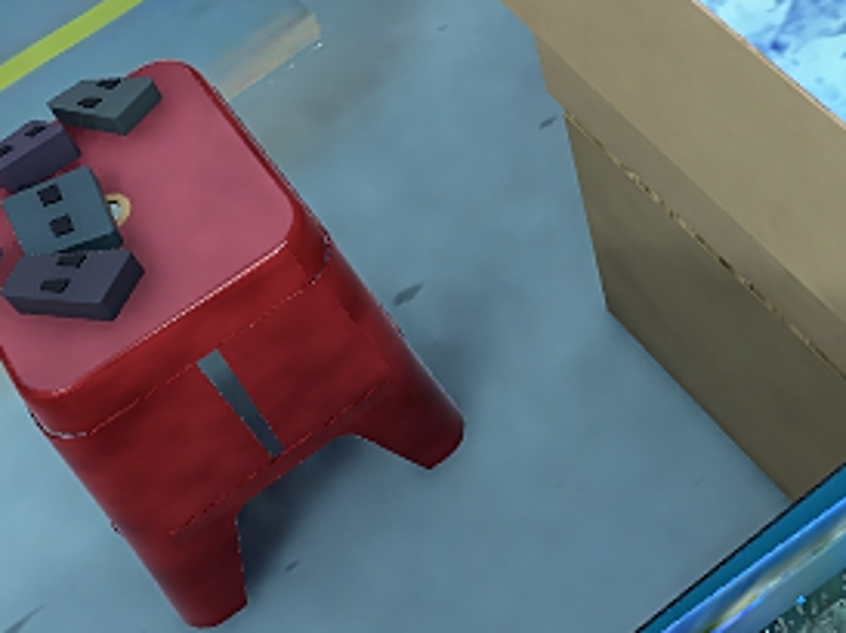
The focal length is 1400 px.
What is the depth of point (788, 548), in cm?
70.3
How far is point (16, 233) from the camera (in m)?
1.256
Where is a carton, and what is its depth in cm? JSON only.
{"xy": [643, 248], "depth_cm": 138.6}
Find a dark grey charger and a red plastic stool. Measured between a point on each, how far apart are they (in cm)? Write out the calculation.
Dark grey charger: pixel (97, 97), depth ≈ 132.9 cm
Red plastic stool: pixel (226, 236), depth ≈ 125.3 cm
Offset in the image plane ≈ 19.0 cm
Depth offset = 132.9 - 125.3 = 7.6 cm
Straight-line distance = √(offset in the image plane² + depth offset²) = √(19.0² + 7.6²) = 20.5 cm
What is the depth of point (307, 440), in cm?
141.3
